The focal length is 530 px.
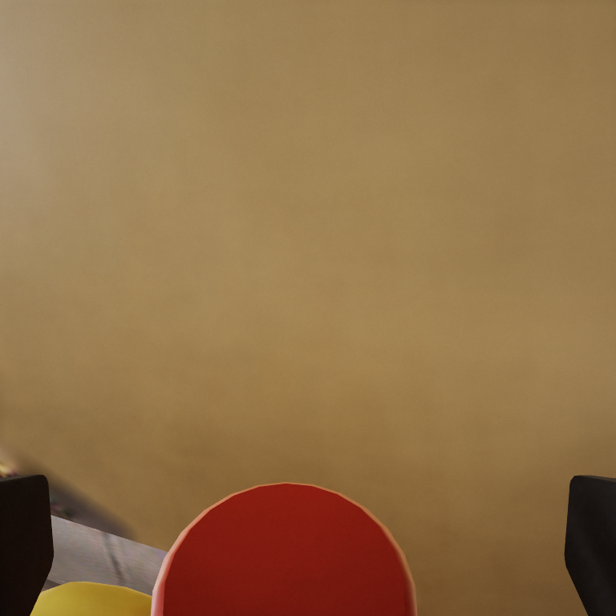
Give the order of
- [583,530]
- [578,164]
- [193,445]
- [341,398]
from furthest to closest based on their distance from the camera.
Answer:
1. [193,445]
2. [341,398]
3. [578,164]
4. [583,530]

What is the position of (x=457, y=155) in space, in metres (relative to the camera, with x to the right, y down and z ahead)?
(0.036, -0.036, 0.127)

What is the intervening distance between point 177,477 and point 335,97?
17.1 centimetres

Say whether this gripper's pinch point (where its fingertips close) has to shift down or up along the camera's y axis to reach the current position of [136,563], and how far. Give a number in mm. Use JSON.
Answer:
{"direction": "down", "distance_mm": 118}

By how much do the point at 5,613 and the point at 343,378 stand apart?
11.9cm

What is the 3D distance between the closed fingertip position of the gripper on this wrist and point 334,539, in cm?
0.7

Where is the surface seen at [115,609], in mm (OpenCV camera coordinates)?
(-40, 63, 111)

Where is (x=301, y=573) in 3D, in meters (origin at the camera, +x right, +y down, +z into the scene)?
(-0.001, 0.038, 0.077)

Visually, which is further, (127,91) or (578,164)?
(127,91)

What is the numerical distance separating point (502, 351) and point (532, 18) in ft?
0.274

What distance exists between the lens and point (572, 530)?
77 mm

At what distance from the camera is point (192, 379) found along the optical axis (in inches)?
7.68

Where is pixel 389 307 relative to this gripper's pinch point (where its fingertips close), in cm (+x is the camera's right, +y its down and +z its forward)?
(2.3, -3.1, 7.6)

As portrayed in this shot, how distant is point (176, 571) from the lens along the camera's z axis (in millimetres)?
77

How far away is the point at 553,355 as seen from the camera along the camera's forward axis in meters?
0.147

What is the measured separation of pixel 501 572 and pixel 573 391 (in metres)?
0.089

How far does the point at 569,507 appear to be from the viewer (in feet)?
0.255

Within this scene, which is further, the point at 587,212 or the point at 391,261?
the point at 391,261

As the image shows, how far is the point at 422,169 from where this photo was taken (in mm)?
131

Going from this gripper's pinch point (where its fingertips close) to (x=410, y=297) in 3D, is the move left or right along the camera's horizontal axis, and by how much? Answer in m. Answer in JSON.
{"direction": "right", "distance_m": 0.029}

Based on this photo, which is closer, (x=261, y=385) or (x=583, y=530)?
(x=583, y=530)

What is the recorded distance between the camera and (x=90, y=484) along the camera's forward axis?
9.99 inches

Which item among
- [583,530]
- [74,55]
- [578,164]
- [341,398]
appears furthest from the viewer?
[341,398]

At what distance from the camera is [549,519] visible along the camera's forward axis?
0.178 metres

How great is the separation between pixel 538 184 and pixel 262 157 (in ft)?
0.227

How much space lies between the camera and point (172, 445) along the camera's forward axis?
21.9 cm

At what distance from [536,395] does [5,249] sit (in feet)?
0.600
